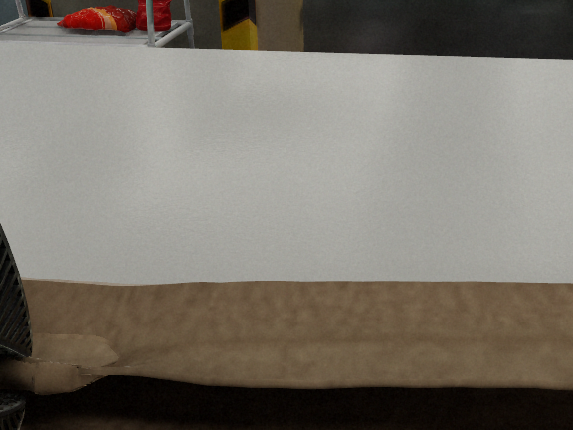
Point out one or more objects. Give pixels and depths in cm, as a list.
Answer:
- snack bag (111, 19): 203.3 cm

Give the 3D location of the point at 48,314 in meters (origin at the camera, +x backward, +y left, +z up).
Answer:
(-0.211, 0.067, -0.028)

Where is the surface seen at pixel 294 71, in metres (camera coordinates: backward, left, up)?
(-0.571, -0.006, 0.110)

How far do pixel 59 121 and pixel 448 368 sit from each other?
366 mm

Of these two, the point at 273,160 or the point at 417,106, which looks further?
the point at 417,106

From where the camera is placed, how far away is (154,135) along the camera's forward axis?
459mm

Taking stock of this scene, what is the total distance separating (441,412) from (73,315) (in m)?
0.112

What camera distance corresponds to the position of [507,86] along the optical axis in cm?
52.3

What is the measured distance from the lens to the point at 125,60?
613 mm

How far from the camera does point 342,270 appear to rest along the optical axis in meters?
0.313

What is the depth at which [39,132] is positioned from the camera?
0.470m

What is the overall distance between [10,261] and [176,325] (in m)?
0.051

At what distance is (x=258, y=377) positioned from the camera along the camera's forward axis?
193 mm

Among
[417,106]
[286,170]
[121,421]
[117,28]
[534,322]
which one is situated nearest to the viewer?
[534,322]

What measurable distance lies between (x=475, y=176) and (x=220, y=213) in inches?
5.33

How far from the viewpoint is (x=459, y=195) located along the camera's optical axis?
0.372 m

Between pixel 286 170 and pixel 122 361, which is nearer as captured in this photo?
pixel 122 361

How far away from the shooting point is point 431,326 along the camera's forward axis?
0.197 m
